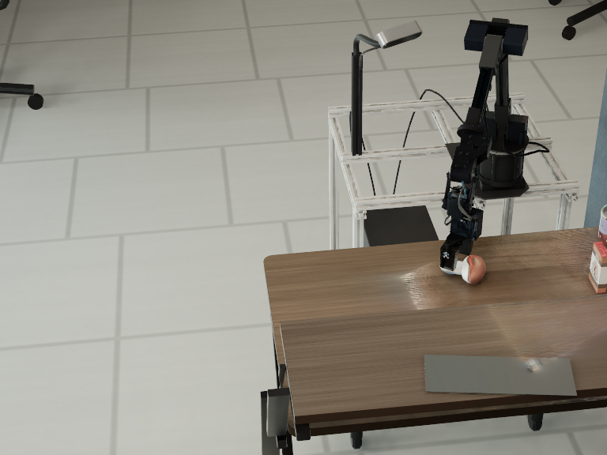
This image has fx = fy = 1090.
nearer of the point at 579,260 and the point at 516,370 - the point at 516,370
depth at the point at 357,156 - 7 feet
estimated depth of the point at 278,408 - 5 feet
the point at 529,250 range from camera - 6 feet
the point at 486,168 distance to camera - 7 feet
